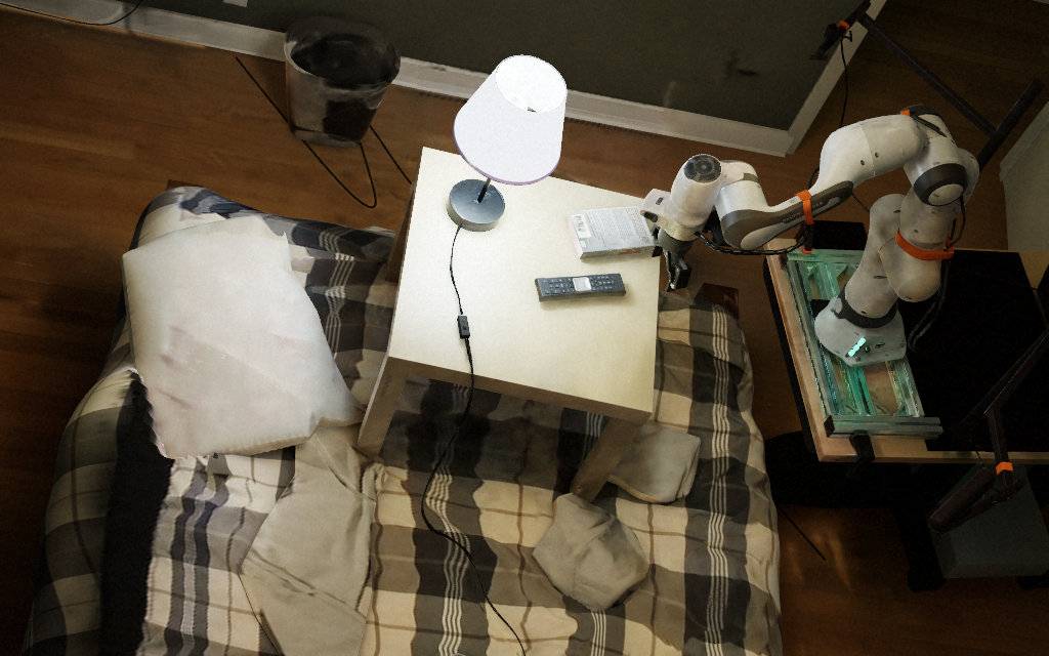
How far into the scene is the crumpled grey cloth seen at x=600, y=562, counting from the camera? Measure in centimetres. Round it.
Estimated at 339 cm.
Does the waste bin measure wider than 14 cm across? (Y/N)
Y
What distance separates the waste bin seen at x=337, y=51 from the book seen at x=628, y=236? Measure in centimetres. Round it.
I get 164 cm.
